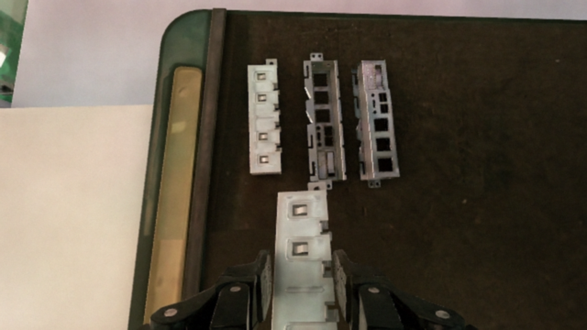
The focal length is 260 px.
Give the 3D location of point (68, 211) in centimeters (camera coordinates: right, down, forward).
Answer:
(-25.6, 5.3, 29.2)

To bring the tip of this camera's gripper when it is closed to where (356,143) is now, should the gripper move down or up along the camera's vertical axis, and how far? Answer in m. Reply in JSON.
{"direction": "up", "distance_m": 0.077}

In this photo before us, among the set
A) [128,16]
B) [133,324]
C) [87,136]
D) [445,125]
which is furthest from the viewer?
[128,16]

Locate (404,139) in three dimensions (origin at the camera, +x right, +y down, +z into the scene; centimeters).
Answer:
(12.1, -2.7, 27.8)

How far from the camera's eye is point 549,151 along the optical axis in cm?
28.3

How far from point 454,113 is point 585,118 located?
0.499ft

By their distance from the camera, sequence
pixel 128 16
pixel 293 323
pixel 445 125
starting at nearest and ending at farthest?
pixel 293 323 → pixel 445 125 → pixel 128 16

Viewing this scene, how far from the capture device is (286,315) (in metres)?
0.120

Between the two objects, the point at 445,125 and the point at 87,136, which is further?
the point at 87,136

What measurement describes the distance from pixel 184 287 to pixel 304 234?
0.165m

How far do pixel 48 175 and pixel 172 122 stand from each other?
0.173 m

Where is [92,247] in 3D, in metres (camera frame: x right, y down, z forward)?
(-0.225, 0.093, 0.287)

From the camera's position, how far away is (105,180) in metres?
0.299

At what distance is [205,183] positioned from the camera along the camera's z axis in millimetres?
257

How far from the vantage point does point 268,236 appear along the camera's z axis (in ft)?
0.842

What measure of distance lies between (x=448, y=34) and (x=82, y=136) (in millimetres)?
448

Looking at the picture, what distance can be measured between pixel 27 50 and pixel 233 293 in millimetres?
553

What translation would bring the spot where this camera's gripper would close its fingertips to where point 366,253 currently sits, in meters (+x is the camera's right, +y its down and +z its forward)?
(0.069, 0.035, 0.118)

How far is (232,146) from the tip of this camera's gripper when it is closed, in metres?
0.164

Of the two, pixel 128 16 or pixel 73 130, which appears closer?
pixel 73 130

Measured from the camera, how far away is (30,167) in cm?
29.8

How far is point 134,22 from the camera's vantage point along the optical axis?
1.374 ft

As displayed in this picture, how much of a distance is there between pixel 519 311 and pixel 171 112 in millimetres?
402

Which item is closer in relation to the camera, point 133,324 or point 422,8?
point 133,324

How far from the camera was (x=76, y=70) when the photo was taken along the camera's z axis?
400 millimetres

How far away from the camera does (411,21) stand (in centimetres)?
30.2

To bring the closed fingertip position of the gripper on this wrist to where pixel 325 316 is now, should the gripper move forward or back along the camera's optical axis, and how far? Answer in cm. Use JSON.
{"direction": "back", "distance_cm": 2.2}
